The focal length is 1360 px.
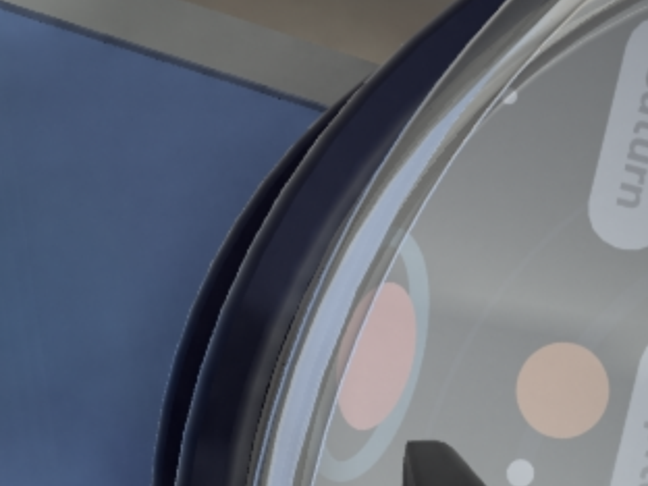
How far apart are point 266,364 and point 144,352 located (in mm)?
81

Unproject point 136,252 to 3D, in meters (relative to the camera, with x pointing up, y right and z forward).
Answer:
(-0.001, -0.026, 0.191)

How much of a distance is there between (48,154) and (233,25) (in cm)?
3.2

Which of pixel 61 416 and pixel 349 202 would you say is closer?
pixel 349 202

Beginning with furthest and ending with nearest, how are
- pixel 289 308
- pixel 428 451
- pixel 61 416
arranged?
pixel 61 416 → pixel 289 308 → pixel 428 451

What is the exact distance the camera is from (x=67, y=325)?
190mm

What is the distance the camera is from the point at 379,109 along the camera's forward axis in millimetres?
112

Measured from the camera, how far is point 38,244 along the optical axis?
0.189m

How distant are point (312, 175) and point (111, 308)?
0.282ft

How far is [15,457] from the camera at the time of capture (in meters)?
0.188

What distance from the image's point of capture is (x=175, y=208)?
7.56 inches

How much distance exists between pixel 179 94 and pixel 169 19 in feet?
0.035

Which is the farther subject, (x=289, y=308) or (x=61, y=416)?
(x=61, y=416)

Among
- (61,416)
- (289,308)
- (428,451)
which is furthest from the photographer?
(61,416)

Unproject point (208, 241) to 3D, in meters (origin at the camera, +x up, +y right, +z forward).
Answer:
(0.000, -0.016, 0.193)

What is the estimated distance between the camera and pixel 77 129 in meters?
0.191

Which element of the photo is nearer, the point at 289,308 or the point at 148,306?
the point at 289,308

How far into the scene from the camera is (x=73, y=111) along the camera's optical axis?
19.1 centimetres

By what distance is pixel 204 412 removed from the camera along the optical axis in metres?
0.109

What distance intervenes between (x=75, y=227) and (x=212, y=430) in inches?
3.42

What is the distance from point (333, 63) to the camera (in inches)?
7.72

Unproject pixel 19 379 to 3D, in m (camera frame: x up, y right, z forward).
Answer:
(-0.019, -0.042, 0.188)

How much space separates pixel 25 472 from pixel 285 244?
92 millimetres
